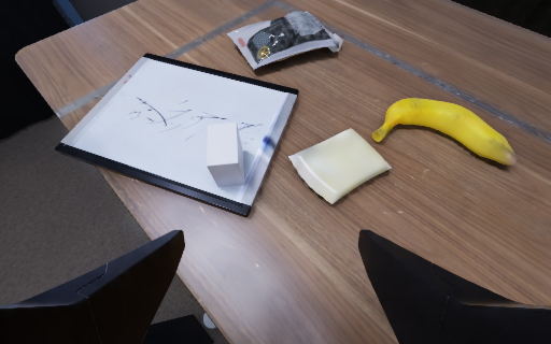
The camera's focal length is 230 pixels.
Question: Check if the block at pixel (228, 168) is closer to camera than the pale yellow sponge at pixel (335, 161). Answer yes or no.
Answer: yes

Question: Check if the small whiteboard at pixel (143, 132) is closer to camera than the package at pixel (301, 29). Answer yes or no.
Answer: yes

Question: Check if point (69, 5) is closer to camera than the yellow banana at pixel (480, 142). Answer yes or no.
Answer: no

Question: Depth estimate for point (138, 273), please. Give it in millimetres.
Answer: 79 mm

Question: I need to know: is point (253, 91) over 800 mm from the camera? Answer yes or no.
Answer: no

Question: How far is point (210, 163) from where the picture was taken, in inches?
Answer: 8.9 in

